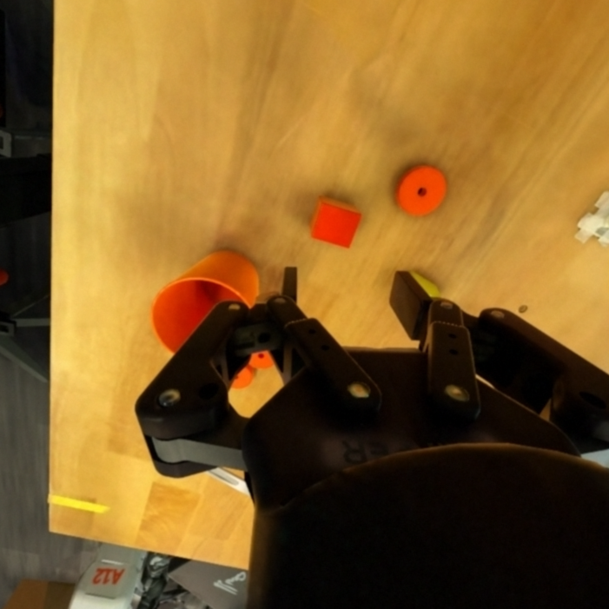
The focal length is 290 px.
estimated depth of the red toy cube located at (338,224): 9.0 in.
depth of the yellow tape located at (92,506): 18.8 in.
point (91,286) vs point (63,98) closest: Point (63,98).
